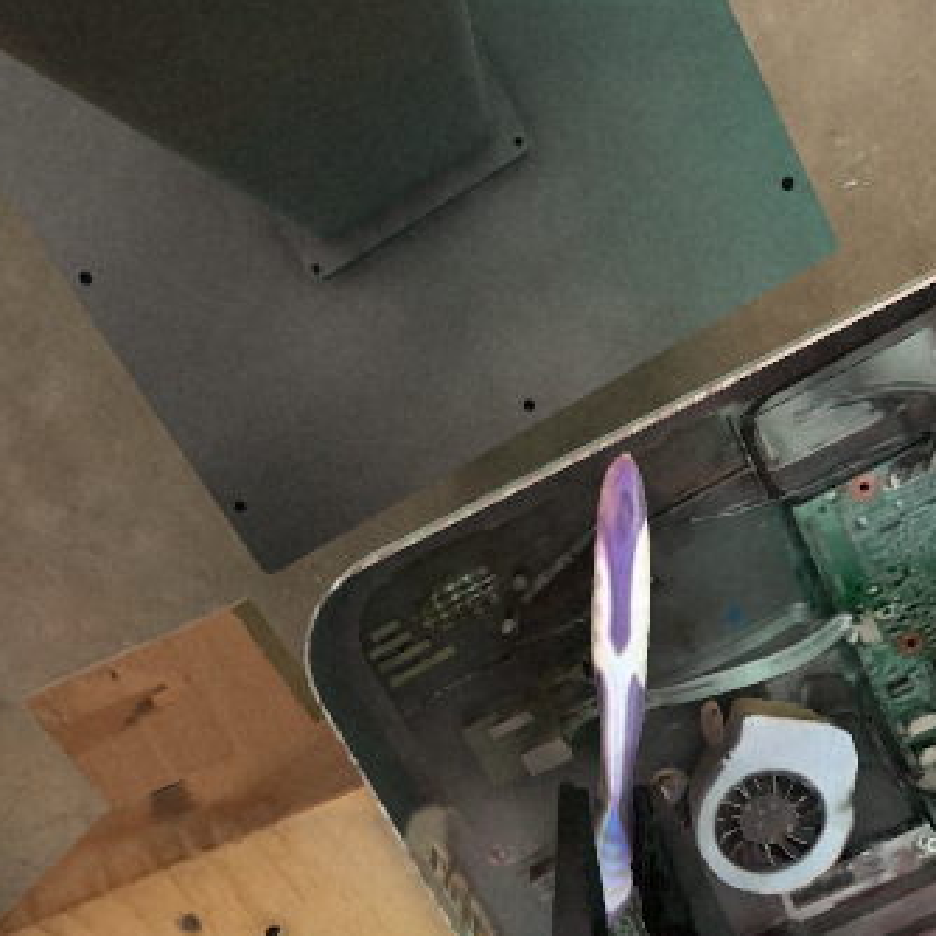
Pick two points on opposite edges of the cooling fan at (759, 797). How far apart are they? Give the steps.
Real span ≈ 5.6 cm
Endpoints: (709, 868), (818, 715)
Span in the image = √((818 - 709)² + (868 - 715)²) = 188 px
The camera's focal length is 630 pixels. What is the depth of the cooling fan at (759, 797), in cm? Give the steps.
Depth = focal length · real span / span in the image = 630 · 5.6 / 188 = 18.8 cm
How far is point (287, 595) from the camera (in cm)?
96.9
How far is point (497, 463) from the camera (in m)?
0.92
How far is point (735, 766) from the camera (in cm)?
18.1
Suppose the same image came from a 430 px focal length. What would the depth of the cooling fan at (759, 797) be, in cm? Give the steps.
Depth = focal length · real span / span in the image = 430 · 5.6 / 188 = 12.8 cm
